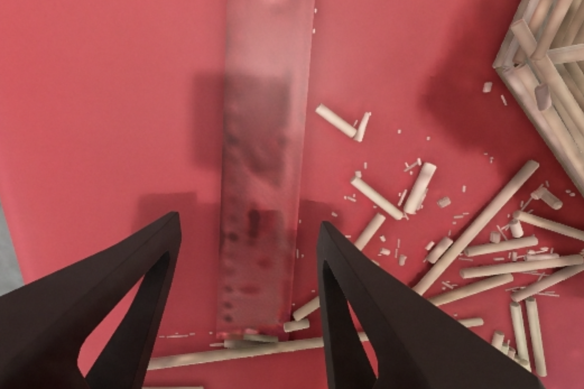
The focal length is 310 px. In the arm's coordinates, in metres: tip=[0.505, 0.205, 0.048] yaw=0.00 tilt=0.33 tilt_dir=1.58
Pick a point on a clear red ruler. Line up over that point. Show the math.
Clear red ruler: pixel (263, 5)
Where the gripper would land: (254, 200)
Gap right in the image ≈ -0.002 m
Gap up in the image ≈ 0.087 m
Image right, in the arm's axes = (cos(yaw), sin(yaw)) = (cos(0.00), sin(0.00)) = (1.000, 0.000)
Image up, in the arm's axes = (-sin(yaw), cos(yaw)) = (0.000, 1.000)
Move = gap right * image right + gap up * image up = -0.002 * (1.000, 0.000) + 0.087 * (0.000, 1.000) = (-0.002, 0.087) m
Target = tip + move = (0.505, 0.205) + (-0.002, 0.087) = (0.503, 0.292) m
Length of the move = sqrt((-0.002)^2 + 0.087^2) = 0.087 m
Already lined up (within 0.02 m)? 0.087 >= 0.02, so no
